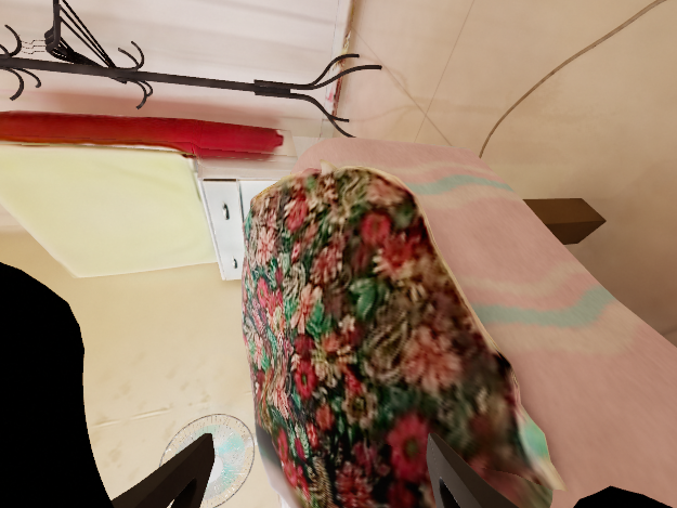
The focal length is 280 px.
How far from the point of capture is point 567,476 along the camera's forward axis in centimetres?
12.8

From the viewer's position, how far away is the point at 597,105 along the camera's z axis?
1.568 feet

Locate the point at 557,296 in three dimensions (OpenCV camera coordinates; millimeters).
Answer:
(178, 35, 224)

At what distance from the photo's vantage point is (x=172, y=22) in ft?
4.328

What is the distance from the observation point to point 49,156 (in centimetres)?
110.8

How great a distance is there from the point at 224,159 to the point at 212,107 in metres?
0.583

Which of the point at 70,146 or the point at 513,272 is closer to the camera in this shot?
the point at 513,272

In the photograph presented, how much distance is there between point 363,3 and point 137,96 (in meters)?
1.248

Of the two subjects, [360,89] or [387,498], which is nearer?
[387,498]

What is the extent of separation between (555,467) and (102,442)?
185.2cm

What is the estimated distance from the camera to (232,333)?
5.649 ft

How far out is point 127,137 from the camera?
3.915ft

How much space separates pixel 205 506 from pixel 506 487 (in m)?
1.640

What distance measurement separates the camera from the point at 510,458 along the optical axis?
0.131 metres

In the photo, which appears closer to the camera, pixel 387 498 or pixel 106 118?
pixel 387 498

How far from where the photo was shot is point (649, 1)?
0.412 metres

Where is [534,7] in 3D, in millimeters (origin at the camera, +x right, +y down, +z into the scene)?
(397, -497, 571)
